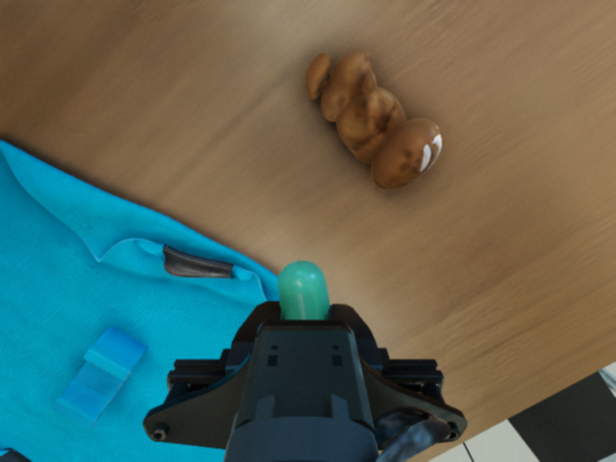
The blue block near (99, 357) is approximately 3 cm in width.
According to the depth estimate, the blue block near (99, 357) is 23 cm from the camera.
